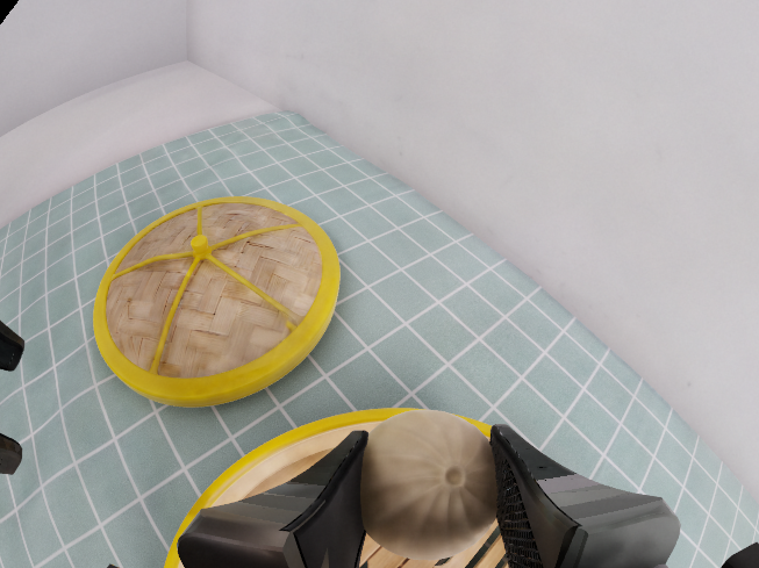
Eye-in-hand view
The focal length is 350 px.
Is the bamboo steamer lid at pixel (223, 325) on the gripper's right or left side?
left

Along the gripper's forward direction, how far do the fingertips have left to the bamboo steamer lid at pixel (223, 325)? [cm]
about 10.7 centimeters

In the eye-in-hand camera, how far vertically is the bamboo steamer lid at pixel (223, 325) from the gripper's approach line? [cm]
1.8 centimeters up

